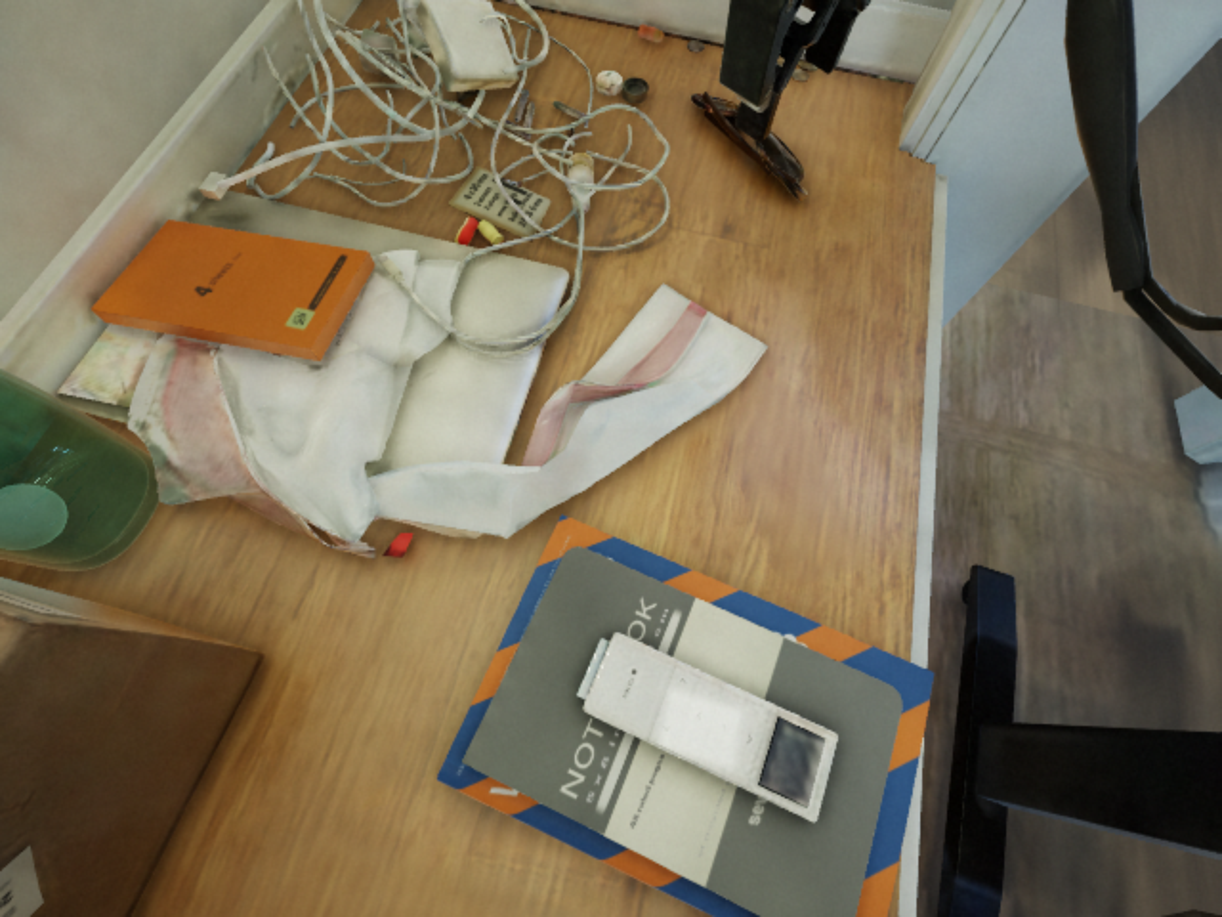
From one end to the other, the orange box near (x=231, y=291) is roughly 6.7 in.
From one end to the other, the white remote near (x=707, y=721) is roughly 5.3 in.
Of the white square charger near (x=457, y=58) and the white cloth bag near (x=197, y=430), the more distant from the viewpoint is the white square charger.
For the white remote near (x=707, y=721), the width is 1.7 in.
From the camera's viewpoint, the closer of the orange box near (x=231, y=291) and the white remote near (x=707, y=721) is the white remote.
